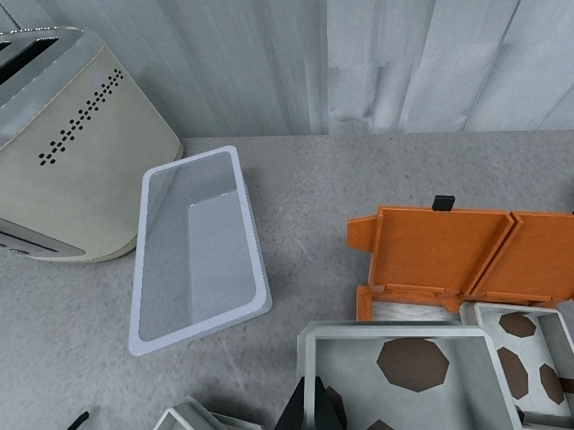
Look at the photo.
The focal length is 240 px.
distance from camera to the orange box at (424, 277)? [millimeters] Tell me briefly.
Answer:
Maybe 175 mm.
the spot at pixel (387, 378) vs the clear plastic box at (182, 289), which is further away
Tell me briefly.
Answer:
The clear plastic box at (182, 289) is more distant.
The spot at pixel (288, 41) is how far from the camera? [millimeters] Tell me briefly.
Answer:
Maybe 267 mm.
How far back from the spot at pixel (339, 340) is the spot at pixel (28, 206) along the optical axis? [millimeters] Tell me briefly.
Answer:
Just about 127 mm.
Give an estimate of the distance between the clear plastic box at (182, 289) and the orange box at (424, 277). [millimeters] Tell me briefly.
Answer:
I'd say 231 mm.
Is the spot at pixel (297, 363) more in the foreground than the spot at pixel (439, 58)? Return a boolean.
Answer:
True
